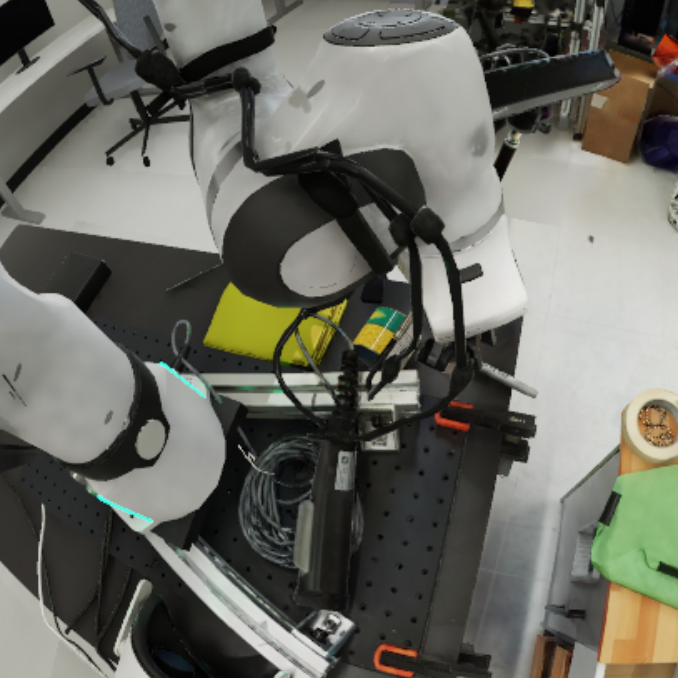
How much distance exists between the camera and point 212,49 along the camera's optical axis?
224mm

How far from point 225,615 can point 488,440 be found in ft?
1.091

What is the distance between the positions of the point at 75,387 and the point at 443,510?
0.347 metres

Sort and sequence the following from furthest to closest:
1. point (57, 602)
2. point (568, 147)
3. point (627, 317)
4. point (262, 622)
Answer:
1. point (568, 147)
2. point (627, 317)
3. point (57, 602)
4. point (262, 622)

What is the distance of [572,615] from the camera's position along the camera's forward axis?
559 millimetres

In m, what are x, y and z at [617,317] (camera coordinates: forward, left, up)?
(1.237, -0.876, 0.057)

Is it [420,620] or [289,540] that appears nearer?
[420,620]

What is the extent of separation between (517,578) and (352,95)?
44.81 inches

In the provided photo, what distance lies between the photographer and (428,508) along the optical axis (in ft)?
1.411

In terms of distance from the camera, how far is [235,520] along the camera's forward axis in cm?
47.2

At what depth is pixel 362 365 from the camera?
54.6 cm

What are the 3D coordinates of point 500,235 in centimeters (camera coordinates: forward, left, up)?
(26.7, -10.1, 6.6)

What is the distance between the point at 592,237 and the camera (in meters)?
1.413

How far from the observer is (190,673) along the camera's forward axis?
0.360 meters

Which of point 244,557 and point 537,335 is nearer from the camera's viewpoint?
point 244,557

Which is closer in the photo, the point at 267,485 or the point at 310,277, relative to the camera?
the point at 310,277

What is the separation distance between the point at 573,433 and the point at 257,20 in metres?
1.212

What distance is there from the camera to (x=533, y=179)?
1.620 meters

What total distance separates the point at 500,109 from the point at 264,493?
1.406 ft

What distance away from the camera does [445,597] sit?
391 mm

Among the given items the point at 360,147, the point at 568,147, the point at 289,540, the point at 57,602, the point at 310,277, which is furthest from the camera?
the point at 568,147

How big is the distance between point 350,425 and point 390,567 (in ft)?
0.487

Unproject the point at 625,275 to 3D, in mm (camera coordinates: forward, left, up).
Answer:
(1302, -967, 207)
